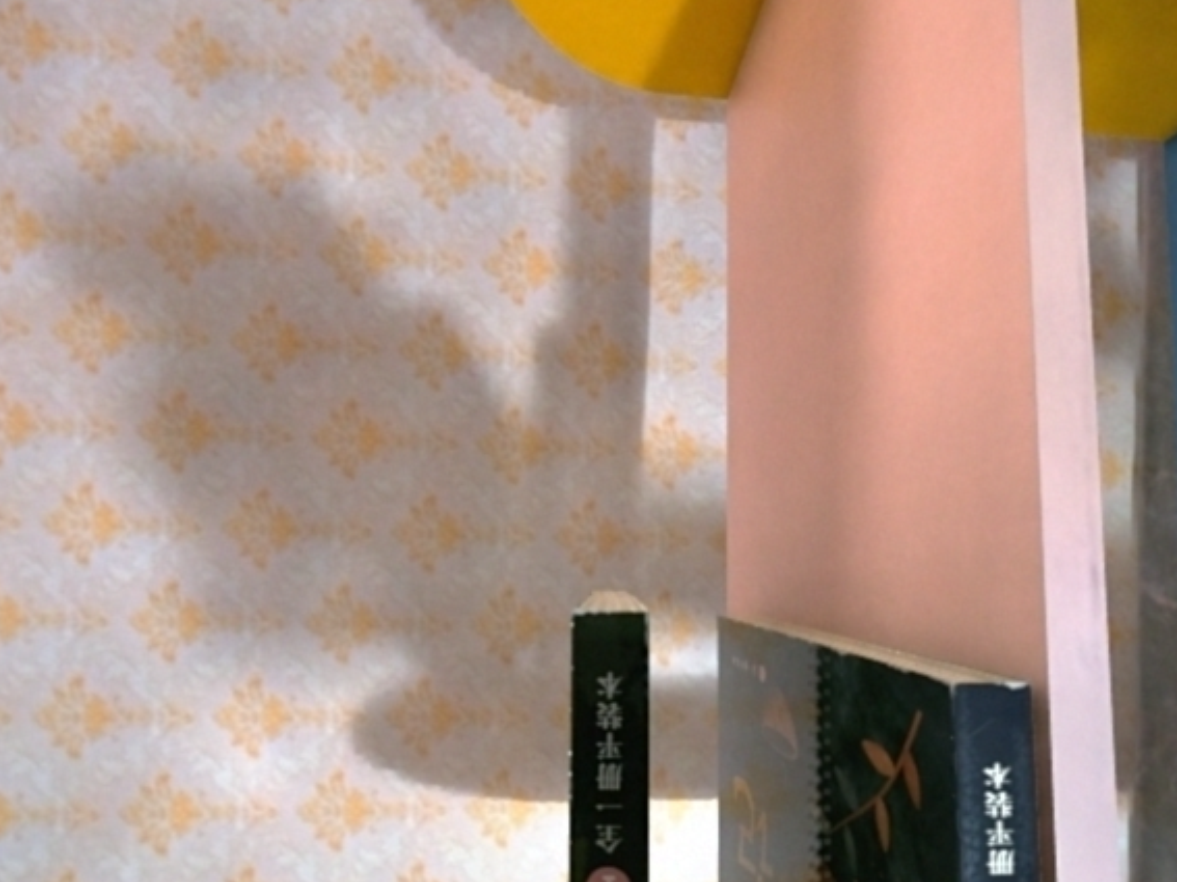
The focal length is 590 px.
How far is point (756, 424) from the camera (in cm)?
26.2
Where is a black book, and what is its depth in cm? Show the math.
Position in the image: (596, 719)
Edge pixels: (569, 878), (649, 878)
Span in pixels = 649 - 569 = 80 px
Actual span ≈ 1.3 cm
Depth = focal length · actual span / span in pixels = 590 · 1.3 / 80 = 9.6 cm
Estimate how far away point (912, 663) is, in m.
0.129
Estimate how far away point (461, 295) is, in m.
0.461
